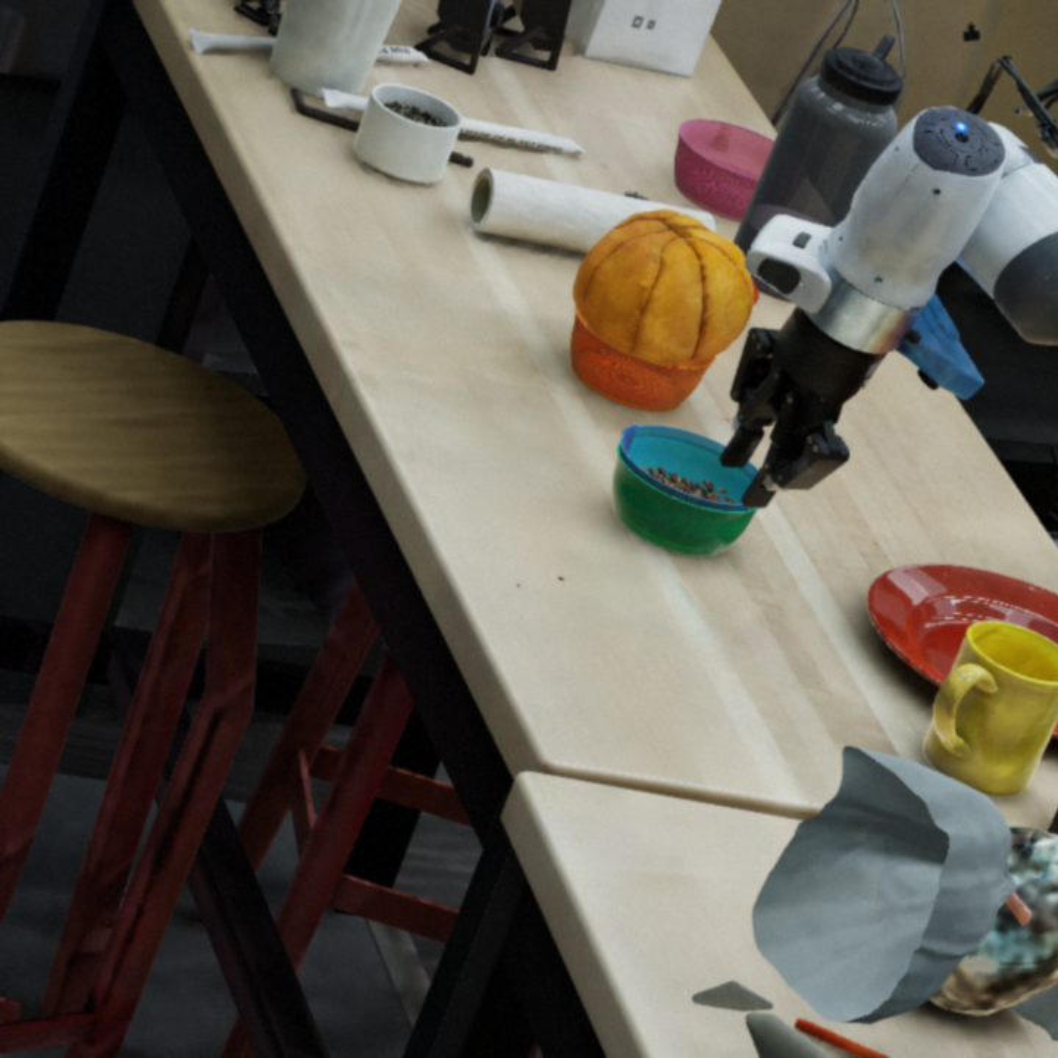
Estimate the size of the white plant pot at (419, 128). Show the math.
True size ≈ 8.0 cm
Opposite edges: (361, 118), (452, 150)
Size in pixels = √((452 - 361)² + (150 - 118)²) = 96 px
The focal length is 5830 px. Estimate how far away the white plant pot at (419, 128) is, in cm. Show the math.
Depth = focal length × true size / size in pixels = 5830 × 8.0 / 96 = 485.8 cm
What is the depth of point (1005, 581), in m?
4.517
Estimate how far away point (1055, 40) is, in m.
6.182
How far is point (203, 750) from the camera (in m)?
5.031
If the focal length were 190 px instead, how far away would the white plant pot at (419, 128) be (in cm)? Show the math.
Depth = focal length × true size / size in pixels = 190 × 8.0 / 96 = 15.8 cm
